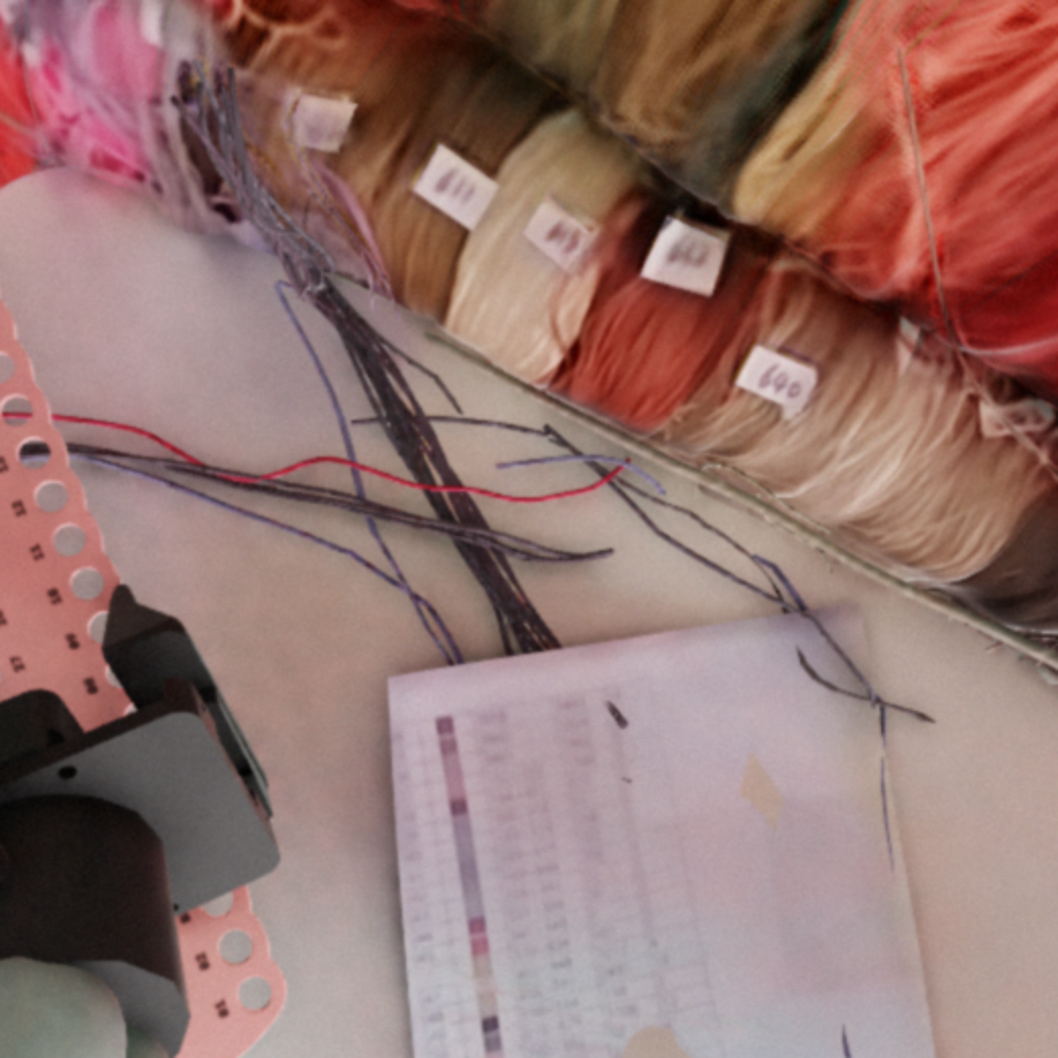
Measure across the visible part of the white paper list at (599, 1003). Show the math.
True size ≈ 20.6 cm
Endpoints: (410, 1018), (923, 978)
Size in the image = √((923 − 410)² + (1018 − 978)²) = 515 px
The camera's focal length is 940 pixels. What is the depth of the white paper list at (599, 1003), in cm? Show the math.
Distance = focal length × true size / size in the image = 940 × 20.6 / 515 = 37.6 cm
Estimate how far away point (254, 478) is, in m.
0.375
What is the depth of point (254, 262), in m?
0.396
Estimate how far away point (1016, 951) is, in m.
0.391
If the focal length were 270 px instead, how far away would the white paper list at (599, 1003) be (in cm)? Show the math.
Distance = focal length × true size / size in the image = 270 × 20.6 / 515 = 10.8 cm
